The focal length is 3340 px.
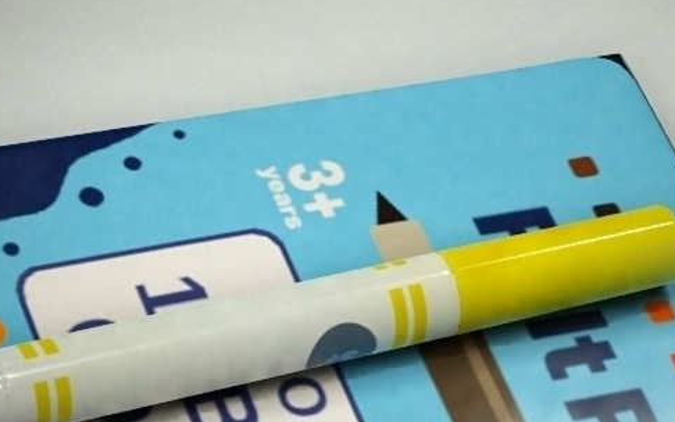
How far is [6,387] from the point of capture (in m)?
0.549

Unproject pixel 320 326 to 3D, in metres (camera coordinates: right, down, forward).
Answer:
(-0.003, 0.020, 0.569)

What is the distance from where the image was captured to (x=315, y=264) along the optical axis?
23.40 inches

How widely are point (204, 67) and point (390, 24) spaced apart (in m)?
0.040

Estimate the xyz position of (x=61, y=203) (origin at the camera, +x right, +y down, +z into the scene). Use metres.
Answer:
(-0.049, -0.001, 0.594)

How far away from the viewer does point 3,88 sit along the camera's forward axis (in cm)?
63.2

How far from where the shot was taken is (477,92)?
0.630 metres

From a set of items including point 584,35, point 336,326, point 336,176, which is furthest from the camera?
point 584,35

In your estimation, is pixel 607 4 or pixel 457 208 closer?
pixel 457 208

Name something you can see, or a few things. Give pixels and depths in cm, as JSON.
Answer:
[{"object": "yellow marker", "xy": [292, 339], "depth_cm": 56.8}]

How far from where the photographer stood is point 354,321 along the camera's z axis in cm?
57.2

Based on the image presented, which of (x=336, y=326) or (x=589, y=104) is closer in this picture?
(x=336, y=326)

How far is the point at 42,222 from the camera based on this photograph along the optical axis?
590 millimetres

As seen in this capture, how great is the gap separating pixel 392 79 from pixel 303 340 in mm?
97

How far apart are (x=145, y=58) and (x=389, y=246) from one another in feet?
0.238

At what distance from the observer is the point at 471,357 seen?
1.926 feet

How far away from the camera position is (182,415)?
568mm
